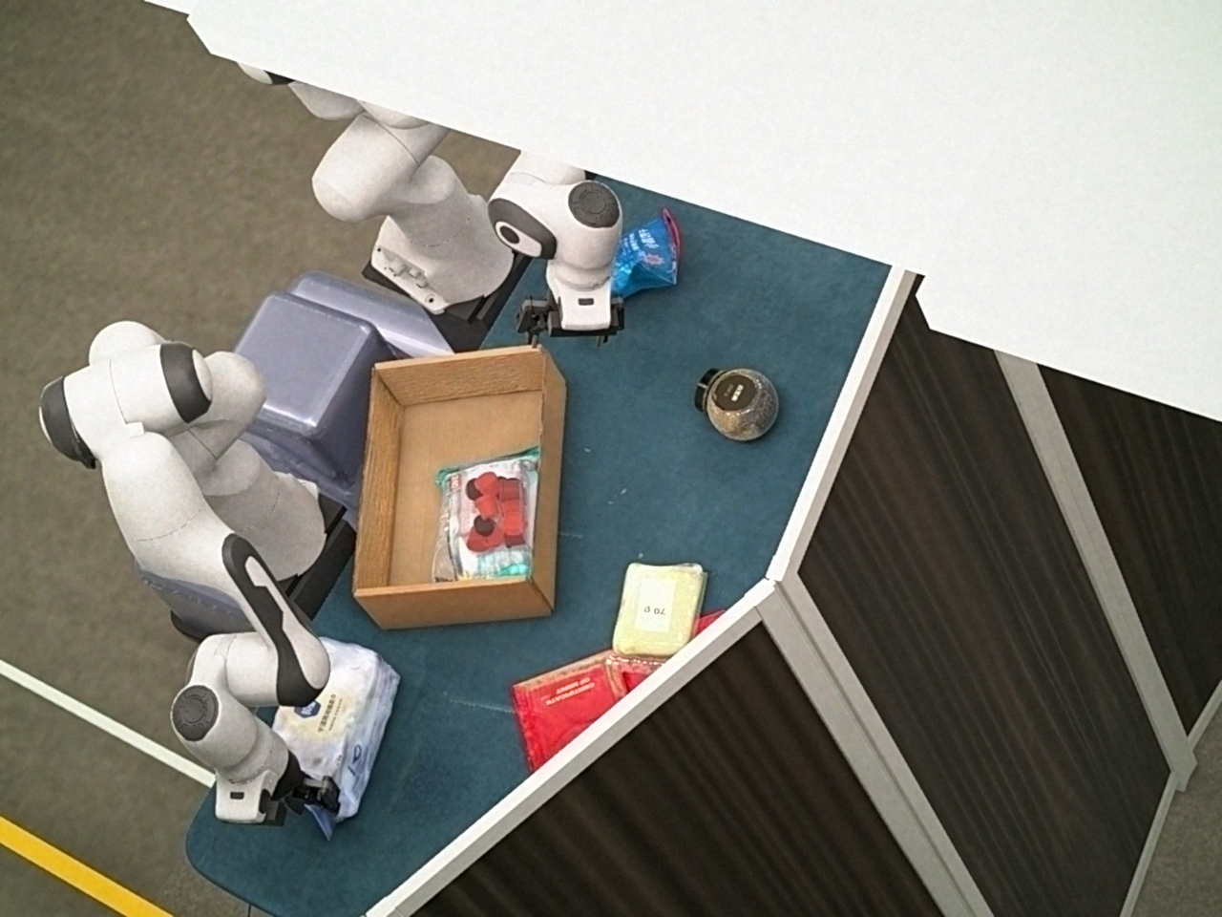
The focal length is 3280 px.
0.2 m: is the jar at (x=739, y=395) wider than that? Write 1 for yes and 0 for no.
0
What distance separates the jar at (x=739, y=395) from the pale yellow packet at (x=660, y=601) (m)? Answer in a sentence.
The jar at (x=739, y=395) and the pale yellow packet at (x=660, y=601) sit about 0.3 m from each other.
